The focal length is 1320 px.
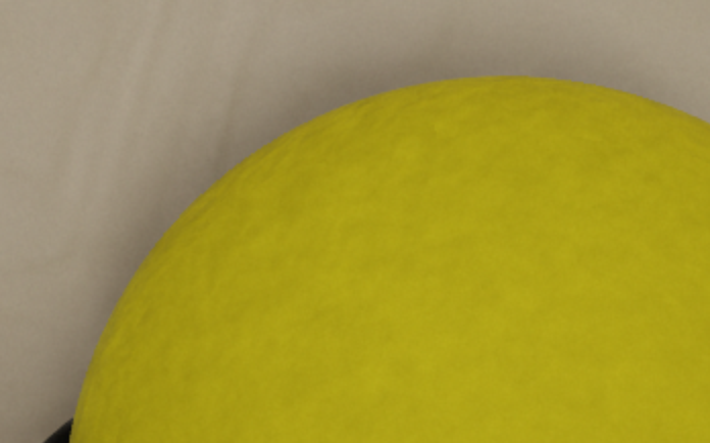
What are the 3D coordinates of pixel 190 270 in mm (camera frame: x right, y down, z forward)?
(-14, 4, 110)

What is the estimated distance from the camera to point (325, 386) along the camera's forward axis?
100mm

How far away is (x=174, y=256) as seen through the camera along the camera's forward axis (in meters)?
0.112

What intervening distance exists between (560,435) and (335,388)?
1.7cm

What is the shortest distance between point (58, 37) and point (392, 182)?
0.216ft

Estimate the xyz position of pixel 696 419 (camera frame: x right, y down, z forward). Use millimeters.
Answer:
(24, 14, 98)

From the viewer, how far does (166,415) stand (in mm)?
106

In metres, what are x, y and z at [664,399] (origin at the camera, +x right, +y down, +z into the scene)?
(0.022, 0.013, 0.098)

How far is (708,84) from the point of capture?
15.3 cm

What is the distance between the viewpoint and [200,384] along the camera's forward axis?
104mm

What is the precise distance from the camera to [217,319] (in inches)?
4.16

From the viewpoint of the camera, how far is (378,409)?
98 mm

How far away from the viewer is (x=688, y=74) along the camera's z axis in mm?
153

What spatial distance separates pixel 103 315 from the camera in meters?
0.156
